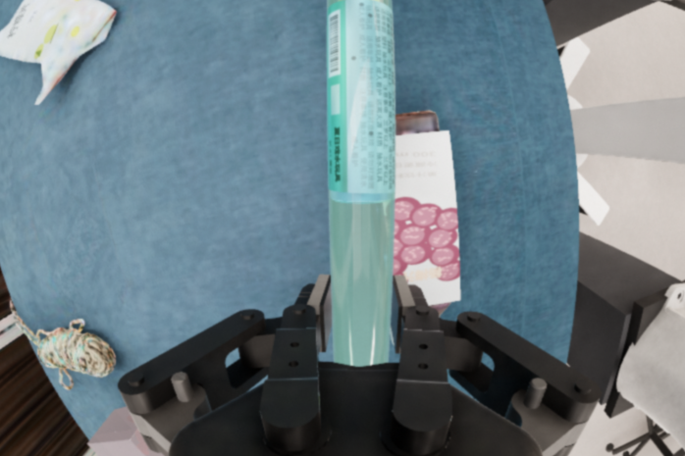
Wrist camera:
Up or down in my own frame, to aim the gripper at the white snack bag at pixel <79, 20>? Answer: up
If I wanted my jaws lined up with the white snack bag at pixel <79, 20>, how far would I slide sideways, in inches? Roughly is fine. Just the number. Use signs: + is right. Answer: -10
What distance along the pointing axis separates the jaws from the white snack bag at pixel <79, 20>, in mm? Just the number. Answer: 63
